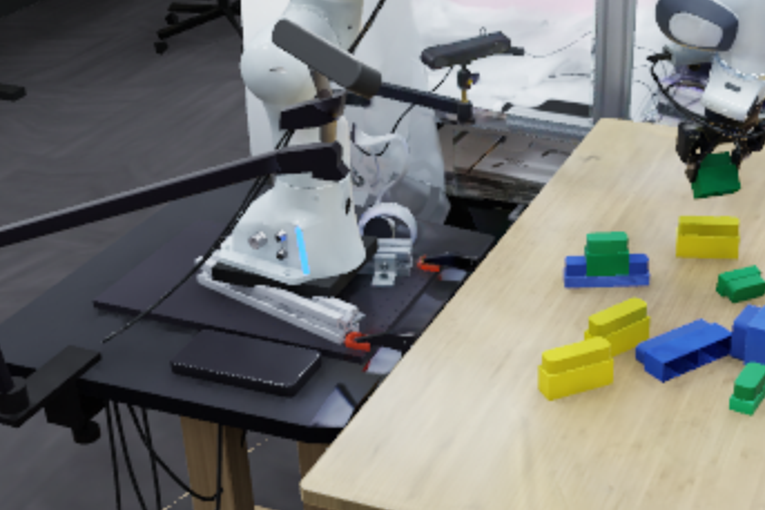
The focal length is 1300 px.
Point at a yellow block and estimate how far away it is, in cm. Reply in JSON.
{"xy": [701, 237], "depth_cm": 198.5}
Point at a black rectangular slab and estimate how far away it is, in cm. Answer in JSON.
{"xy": [266, 361], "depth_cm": 182.6}
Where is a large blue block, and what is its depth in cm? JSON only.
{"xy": [667, 350], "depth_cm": 171.4}
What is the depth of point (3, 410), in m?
1.743
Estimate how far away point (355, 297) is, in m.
1.997
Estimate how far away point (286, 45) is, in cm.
133.8
